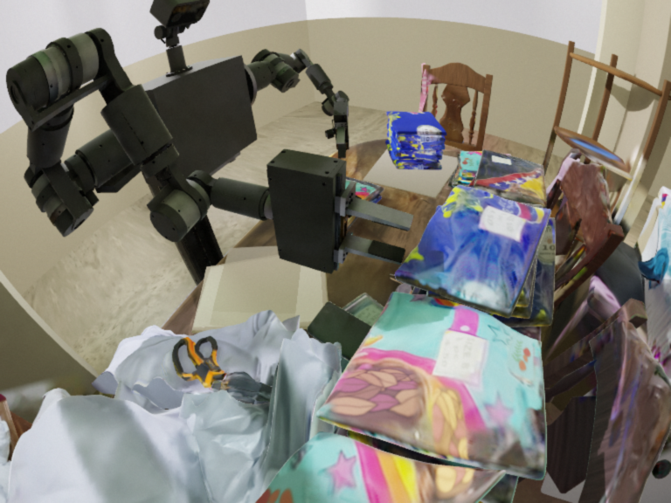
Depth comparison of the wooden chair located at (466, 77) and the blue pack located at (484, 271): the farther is the wooden chair.
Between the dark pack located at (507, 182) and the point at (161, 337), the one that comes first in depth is the point at (161, 337).
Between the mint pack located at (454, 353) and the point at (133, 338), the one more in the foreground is the mint pack located at (454, 353).
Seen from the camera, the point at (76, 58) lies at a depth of 22.5 centimetres.
